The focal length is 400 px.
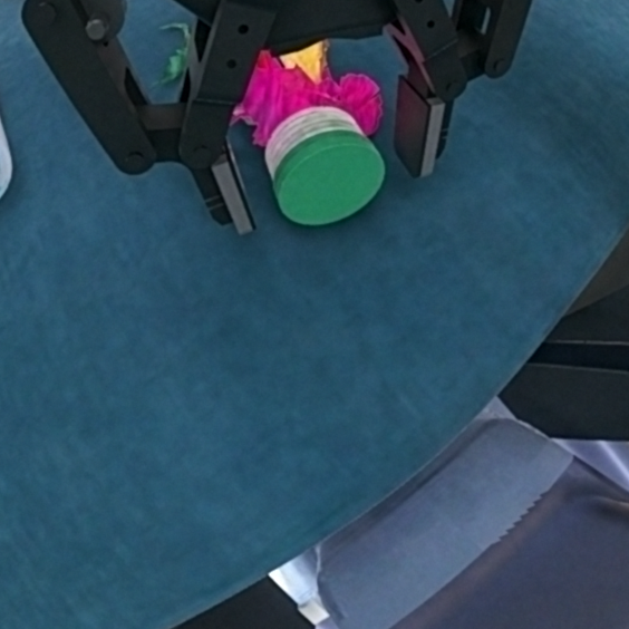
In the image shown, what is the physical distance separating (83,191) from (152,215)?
0.153 ft

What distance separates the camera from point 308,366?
0.151 m

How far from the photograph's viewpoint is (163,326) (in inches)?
6.14

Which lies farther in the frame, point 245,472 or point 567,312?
point 567,312

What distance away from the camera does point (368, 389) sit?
0.148 meters

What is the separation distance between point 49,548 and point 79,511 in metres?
0.030

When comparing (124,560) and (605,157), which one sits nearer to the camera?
(124,560)

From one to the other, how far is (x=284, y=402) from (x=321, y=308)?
0.126 feet

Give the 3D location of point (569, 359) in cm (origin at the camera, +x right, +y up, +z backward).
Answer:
(11.5, -2.4, -15.8)

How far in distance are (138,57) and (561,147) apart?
0.832 ft

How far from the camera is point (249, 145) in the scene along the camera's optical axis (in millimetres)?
175

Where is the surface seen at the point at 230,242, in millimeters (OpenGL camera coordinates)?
(-35, 29, -164)

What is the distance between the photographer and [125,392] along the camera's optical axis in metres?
0.150

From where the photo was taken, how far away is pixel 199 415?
0.484 ft

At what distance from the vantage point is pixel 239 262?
16.1 cm

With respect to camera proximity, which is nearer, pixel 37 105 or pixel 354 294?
pixel 354 294

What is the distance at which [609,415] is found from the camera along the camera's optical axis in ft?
0.885

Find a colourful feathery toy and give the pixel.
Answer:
[331,161]
